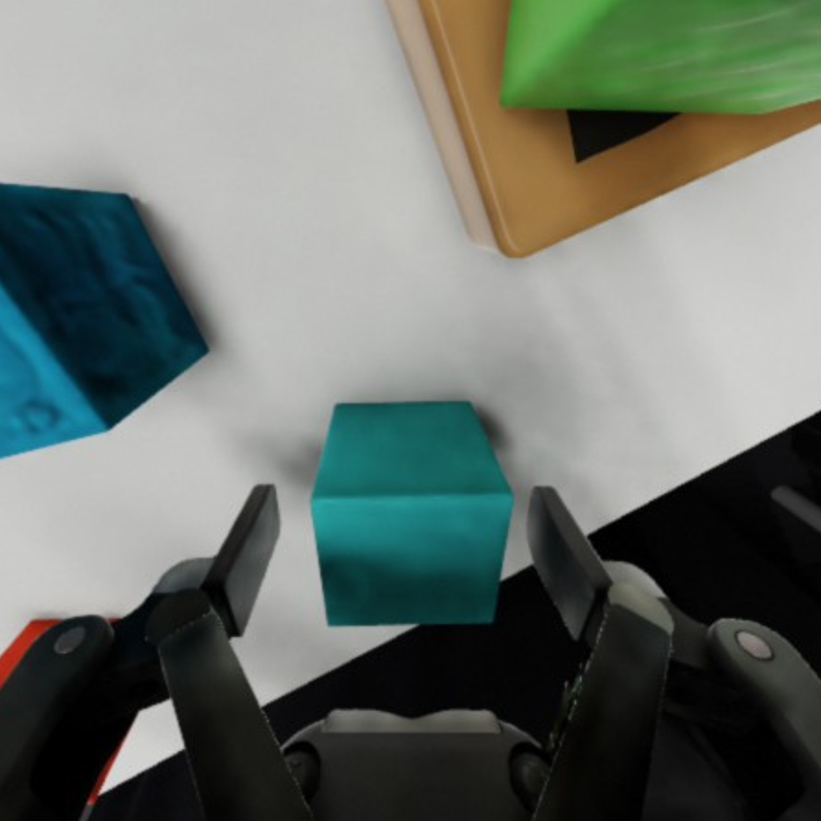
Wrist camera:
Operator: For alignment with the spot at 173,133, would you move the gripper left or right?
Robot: left
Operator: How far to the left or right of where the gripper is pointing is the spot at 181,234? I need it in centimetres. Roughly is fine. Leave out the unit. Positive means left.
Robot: +7
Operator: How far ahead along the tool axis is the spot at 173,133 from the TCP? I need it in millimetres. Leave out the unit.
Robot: 19
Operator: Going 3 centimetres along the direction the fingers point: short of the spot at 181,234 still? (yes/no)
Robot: no
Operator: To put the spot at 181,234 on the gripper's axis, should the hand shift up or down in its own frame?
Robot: up
